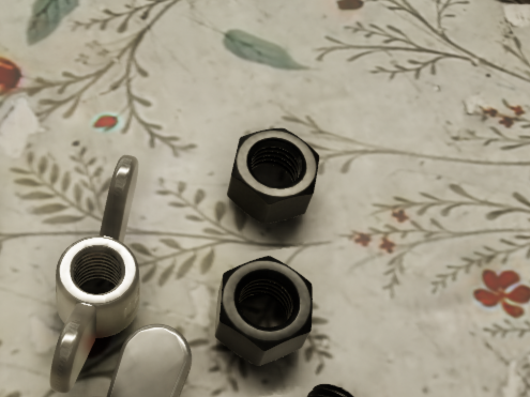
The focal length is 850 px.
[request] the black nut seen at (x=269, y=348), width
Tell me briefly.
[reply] Somewhere near 22 mm.
